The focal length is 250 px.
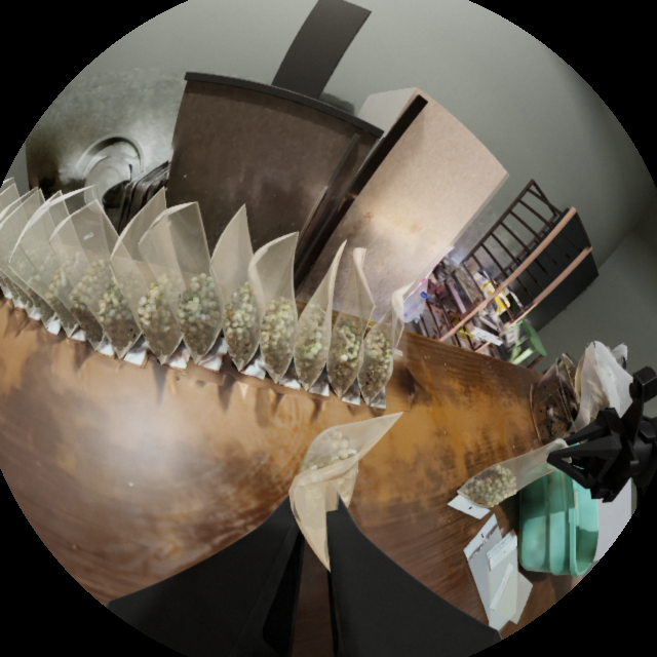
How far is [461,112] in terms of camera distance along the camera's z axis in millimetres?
948

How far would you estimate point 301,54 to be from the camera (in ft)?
1.642

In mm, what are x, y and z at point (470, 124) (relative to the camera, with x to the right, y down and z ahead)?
(913, -1308, 1002)

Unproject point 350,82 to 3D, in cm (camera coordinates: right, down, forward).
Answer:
(12.3, -137.1, 87.8)

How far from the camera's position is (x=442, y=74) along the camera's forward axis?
76.5 cm

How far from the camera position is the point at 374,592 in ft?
0.072

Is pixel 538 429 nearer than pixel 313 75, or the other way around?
pixel 538 429

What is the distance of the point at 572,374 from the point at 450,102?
1.576 metres

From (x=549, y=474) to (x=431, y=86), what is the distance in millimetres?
1784

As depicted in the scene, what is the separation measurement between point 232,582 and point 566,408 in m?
0.645

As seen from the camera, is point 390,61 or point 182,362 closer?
point 182,362

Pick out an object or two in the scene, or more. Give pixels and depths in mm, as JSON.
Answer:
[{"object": "clear plastic bag", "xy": [504, 475], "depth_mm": 188}, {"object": "filled bean bag", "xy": [317, 488], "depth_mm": 58}]

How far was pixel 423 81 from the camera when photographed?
829mm

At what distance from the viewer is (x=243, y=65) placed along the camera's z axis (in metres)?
0.734

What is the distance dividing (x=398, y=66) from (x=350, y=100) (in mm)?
377

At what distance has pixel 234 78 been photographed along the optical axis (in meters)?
0.373

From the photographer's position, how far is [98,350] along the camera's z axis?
0.539ft

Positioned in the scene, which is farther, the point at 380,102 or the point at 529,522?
the point at 380,102
